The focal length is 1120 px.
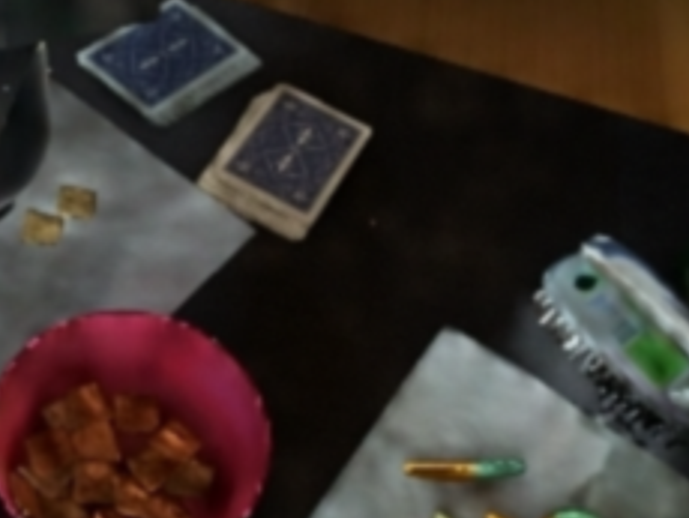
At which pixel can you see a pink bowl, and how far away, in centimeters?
[193, 360], 51.7 centimeters

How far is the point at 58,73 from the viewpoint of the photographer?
2.089 feet

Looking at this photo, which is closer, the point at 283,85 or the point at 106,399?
the point at 106,399

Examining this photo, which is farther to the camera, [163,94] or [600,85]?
[600,85]

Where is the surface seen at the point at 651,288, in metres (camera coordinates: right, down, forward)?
(0.149, 0.014, 0.567)

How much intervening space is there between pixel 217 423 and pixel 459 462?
117 mm

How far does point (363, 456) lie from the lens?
54.1cm

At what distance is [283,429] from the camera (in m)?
0.540

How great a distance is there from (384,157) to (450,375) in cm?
14.9

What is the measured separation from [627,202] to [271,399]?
10.76 inches

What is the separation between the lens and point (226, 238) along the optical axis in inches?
23.42

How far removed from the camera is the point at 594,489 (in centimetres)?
56.5

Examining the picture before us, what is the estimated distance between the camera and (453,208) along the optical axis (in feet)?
2.148

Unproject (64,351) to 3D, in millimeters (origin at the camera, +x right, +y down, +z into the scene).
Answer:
(-127, 42, 501)

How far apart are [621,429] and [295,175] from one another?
0.218 meters

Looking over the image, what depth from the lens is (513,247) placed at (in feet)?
2.129

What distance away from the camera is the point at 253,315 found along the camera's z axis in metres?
0.574
